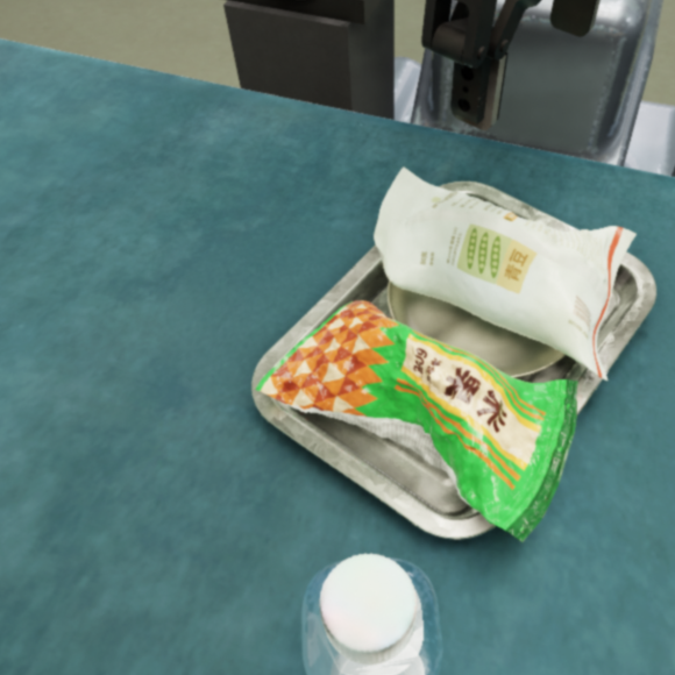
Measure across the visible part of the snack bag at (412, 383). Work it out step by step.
Real size ≈ 17.3 cm
Edges: (316, 328), (563, 469)
Size in the image = sqrt((563 - 316)^2 + (469 - 328)^2) = 284 px
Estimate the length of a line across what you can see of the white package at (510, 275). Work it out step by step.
Real size ≈ 15.5 cm
Edges: (373, 238), (609, 302)
Size in the image = sqrt((609 - 373)^2 + (302 - 238)^2) = 245 px
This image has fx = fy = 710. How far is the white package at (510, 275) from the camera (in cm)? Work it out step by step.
Depth = focal length * real size / size in the image = 710 * 15.5 / 245 = 44.9 cm
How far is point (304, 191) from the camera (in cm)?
57.9
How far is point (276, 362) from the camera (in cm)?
46.2
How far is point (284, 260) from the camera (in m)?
0.538
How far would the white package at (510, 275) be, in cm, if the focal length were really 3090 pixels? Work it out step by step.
Depth = focal length * real size / size in the image = 3090 * 15.5 / 245 = 195.5 cm
